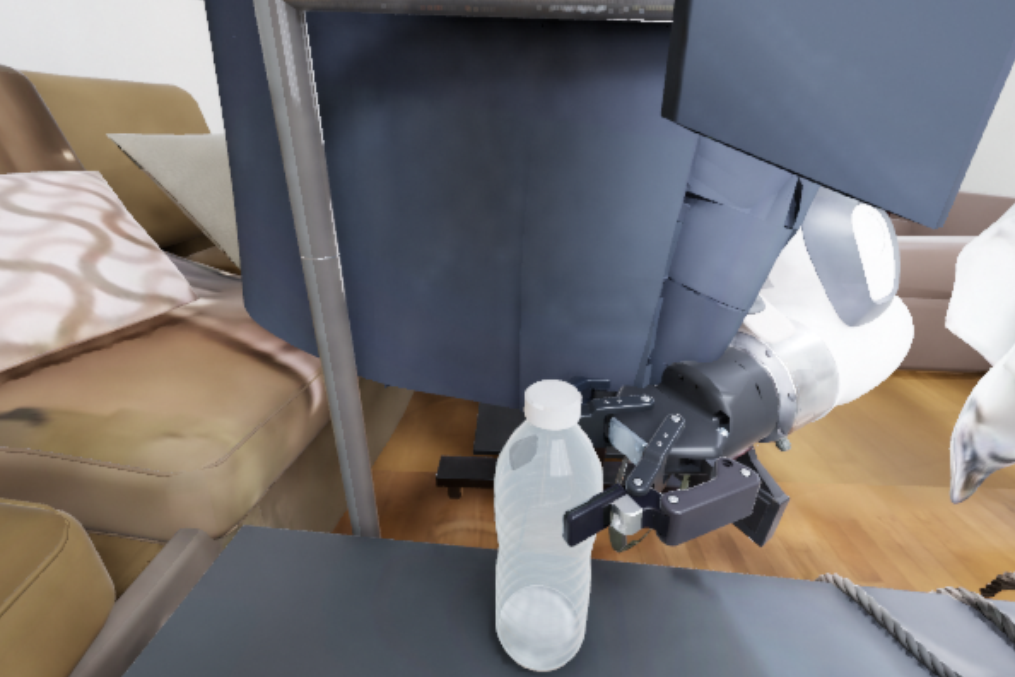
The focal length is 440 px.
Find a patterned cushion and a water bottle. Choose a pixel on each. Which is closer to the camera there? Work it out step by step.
Patterned cushion: pixel (9, 274), depth ≈ 59.2 cm
Water bottle: pixel (530, 529), depth ≈ 23.2 cm
Compare the depths: 23.2 < 59.2
Answer: water bottle
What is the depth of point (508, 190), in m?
0.28
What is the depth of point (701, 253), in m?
0.27
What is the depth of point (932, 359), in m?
1.55
